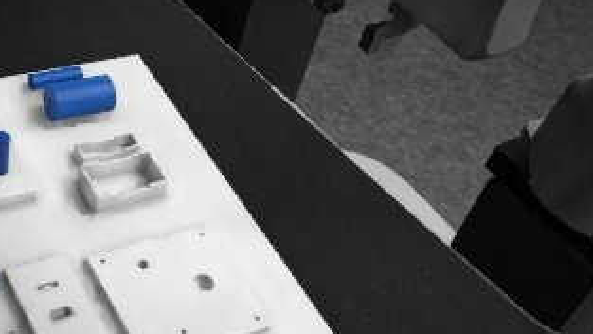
the depth at the white board?
Answer: 82.4 cm
Find the depth of the thick blue cylinder near x=71, y=95.
Answer: 86.3 cm
What's the thick blue cylinder near x=71, y=95's width?
Answer: 3.1 cm
Give an estimate of the overall length of the thick blue cylinder near x=71, y=95.
Answer: 6.4 cm
Depth of the blue peg near x=0, y=143 from the viewer?
Answer: 78.2 cm
